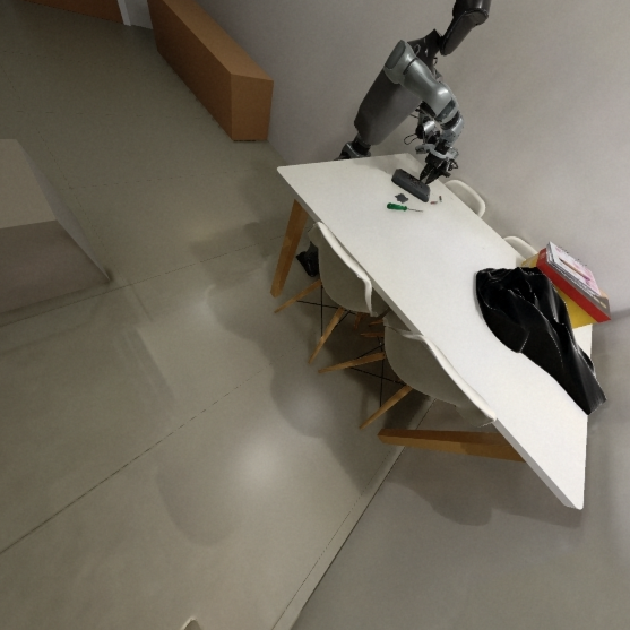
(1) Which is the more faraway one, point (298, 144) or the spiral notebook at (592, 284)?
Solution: The more distant is point (298, 144).
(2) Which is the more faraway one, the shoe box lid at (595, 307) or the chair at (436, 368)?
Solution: The more distant is the shoe box lid.
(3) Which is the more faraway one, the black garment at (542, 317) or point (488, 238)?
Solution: The more distant is point (488, 238).
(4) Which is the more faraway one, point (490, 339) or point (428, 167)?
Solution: The more distant is point (428, 167).
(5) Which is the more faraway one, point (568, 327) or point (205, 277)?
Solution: The more distant is point (205, 277).
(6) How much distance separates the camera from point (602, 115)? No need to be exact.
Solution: It's about 26 in away.
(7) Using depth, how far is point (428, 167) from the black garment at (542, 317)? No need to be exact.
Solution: Estimated: 26 in.
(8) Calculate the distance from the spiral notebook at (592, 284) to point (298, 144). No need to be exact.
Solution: Looks like 83 in.
